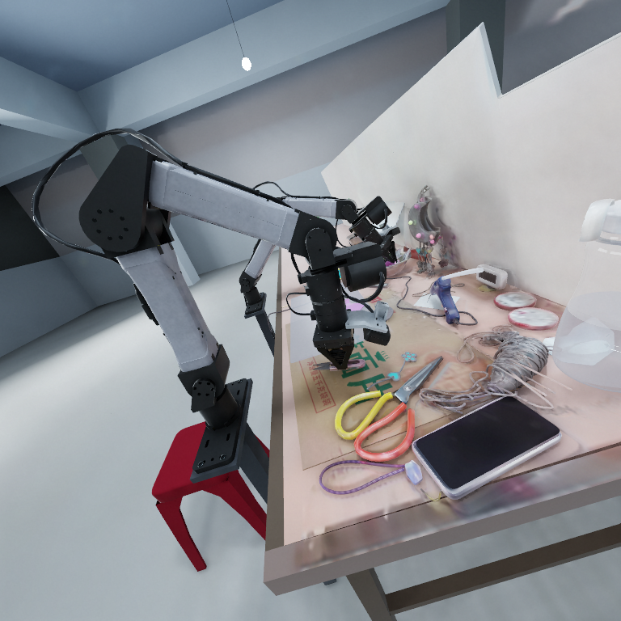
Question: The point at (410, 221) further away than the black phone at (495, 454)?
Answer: yes

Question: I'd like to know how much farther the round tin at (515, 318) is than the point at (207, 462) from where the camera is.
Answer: The distance from the camera to the round tin at (515, 318) minus the distance to the point at (207, 462) comes out to 0.090 m.

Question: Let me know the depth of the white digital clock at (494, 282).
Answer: The white digital clock at (494, 282) sits 0.583 m from the camera.

